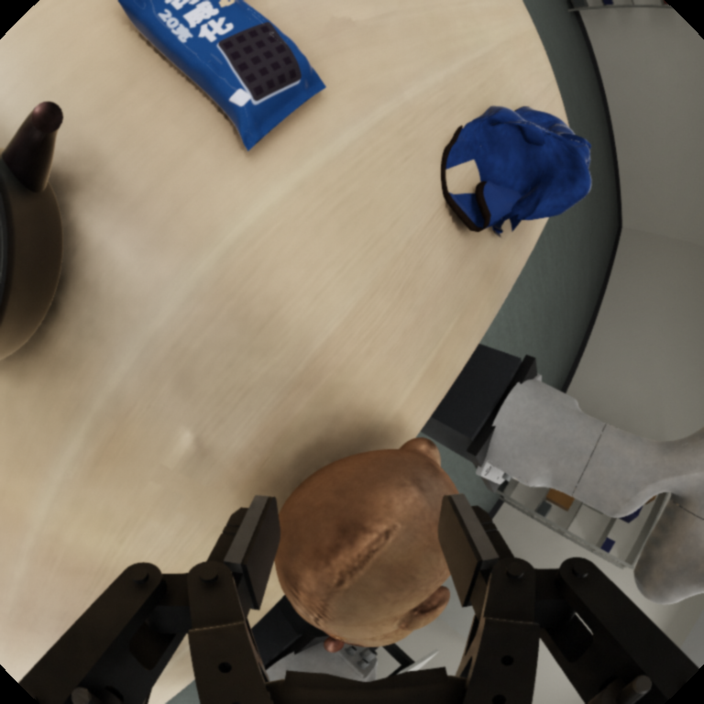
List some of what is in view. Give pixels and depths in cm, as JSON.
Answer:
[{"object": "blue cloth", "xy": [528, 144], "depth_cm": 22.6}, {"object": "blue snack packet", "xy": [218, 38], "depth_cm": 8.8}]

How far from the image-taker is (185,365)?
15.3 centimetres

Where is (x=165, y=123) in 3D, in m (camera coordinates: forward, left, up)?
(0.107, 0.087, 0.107)

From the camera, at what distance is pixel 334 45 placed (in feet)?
0.448

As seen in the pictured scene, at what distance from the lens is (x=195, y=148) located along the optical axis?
0.398 ft

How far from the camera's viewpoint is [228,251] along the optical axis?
0.150m

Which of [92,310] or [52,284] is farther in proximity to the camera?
[92,310]

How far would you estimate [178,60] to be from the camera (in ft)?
0.290

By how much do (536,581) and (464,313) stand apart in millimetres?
257

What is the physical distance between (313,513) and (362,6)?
331 mm

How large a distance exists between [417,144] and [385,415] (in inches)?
8.44

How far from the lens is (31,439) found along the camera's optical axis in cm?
10.4

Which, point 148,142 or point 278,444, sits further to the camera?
point 278,444

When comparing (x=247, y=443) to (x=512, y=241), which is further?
(x=512, y=241)

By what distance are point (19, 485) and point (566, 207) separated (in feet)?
1.486

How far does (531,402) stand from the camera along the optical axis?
0.385 meters

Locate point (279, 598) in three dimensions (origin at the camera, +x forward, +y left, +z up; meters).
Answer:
(0.260, 0.075, -0.252)

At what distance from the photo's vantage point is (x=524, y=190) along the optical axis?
0.251 meters
